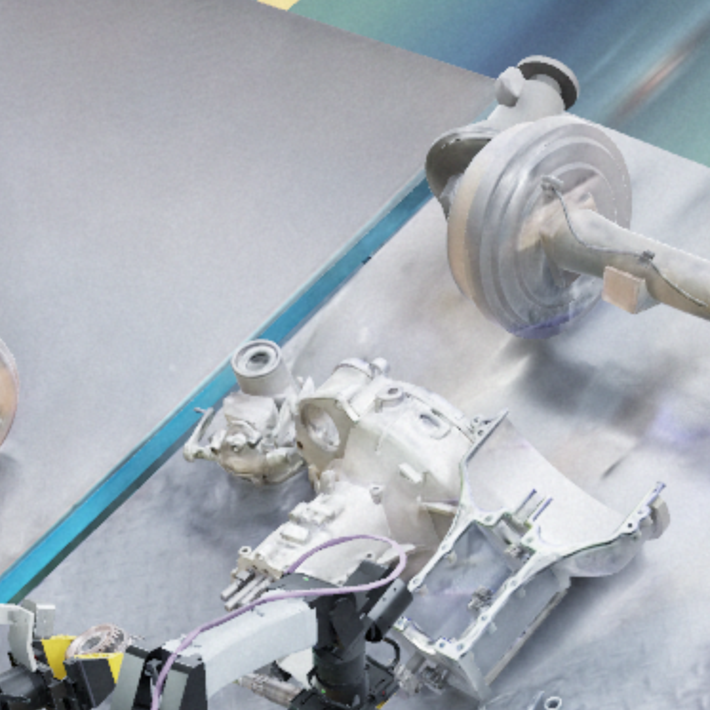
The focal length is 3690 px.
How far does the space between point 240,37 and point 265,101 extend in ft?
0.571

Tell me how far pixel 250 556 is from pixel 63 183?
1.034 meters

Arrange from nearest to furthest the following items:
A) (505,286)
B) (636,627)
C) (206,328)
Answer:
(636,627), (505,286), (206,328)

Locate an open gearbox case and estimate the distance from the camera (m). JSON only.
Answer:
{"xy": [522, 503], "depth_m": 4.182}

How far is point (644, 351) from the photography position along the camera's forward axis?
4.502 meters

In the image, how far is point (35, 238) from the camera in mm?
5088

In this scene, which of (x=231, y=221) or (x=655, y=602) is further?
(x=231, y=221)

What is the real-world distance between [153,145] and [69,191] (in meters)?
0.133

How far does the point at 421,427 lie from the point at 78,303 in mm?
770

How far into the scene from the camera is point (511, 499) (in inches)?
169.28

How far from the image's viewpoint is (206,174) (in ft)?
16.598

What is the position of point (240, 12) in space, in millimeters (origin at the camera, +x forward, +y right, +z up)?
(5316, -164, 493)

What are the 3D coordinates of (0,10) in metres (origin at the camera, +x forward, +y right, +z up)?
(5.540, -0.531, 0.517)

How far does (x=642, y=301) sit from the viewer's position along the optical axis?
4350mm

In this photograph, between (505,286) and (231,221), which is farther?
(231,221)

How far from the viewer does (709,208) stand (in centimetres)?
465.9

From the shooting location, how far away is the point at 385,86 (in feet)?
16.612

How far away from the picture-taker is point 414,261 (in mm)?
4777

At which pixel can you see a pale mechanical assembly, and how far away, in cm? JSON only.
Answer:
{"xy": [250, 412], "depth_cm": 449.9}
